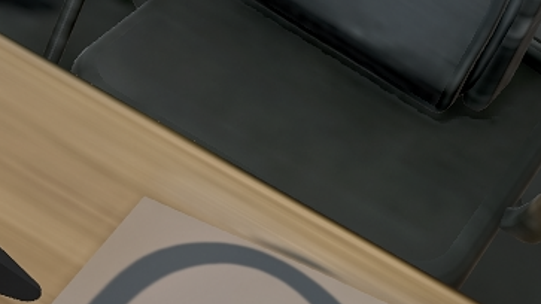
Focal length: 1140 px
[request] Distance of point (394, 78) from the lens?
[reply] about 1.25 m
[request] Give me the range from the camera to point (403, 218).
[reply] about 1.15 m
[request] what is distance of point (203, 285) to the camera
[reply] about 0.63 m
[request] Say how far point (394, 78) is from point (236, 134).
[reply] about 0.19 m
[request] What depth does the camera see point (412, 100) at?
[reply] about 1.27 m
[request] How far is point (403, 218) located from point (234, 112)?
[reply] about 0.21 m
[request] Let me know the depth of point (376, 70).
[reply] about 1.26 m
[request] What is the Euclidean distance between point (412, 100) and point (376, 70)?
[reply] about 0.05 m
